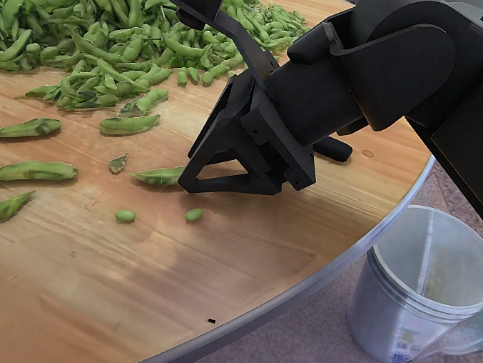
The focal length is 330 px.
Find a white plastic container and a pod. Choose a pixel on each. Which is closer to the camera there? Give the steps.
White plastic container: pixel (394, 321), depth ≈ 81.2 cm
Pod: pixel (207, 81), depth ≈ 40.1 cm
Comparison: 40.1 < 81.2
Closer to the camera: pod
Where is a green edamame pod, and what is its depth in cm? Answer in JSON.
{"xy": [58, 174], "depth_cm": 25.8}
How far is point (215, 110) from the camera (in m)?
0.26
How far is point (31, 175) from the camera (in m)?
0.26
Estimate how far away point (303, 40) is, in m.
0.20
